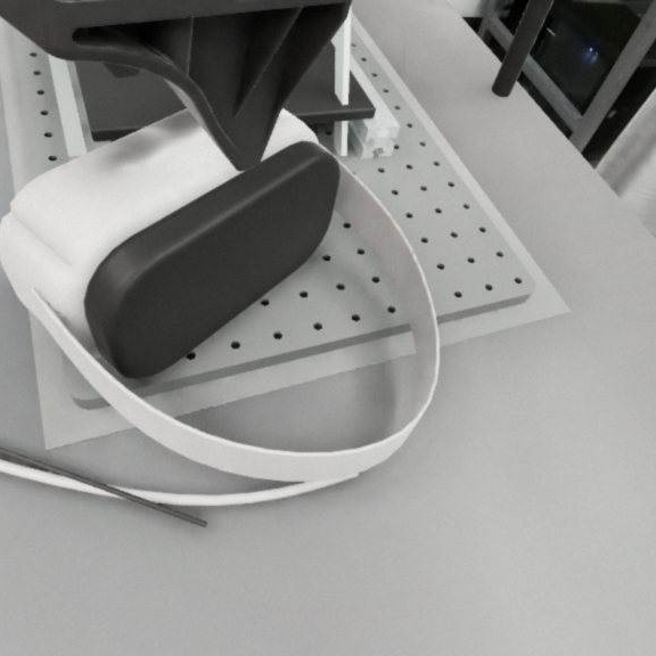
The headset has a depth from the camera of 237 mm.
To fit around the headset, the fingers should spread 194 mm.
